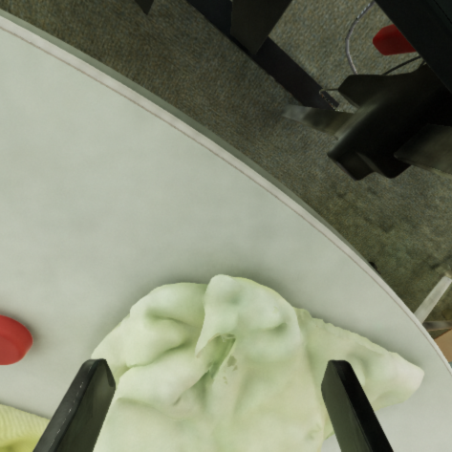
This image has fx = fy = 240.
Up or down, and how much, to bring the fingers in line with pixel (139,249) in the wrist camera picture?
Up: 0.025 m.
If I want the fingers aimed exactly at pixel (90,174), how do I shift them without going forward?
Left: 0.057 m, up: 0.065 m.
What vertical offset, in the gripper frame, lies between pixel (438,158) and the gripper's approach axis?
Up: 0.074 m.
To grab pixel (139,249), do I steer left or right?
Left.
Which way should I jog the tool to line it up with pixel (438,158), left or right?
Right.
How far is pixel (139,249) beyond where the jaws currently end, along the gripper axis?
0.034 m.
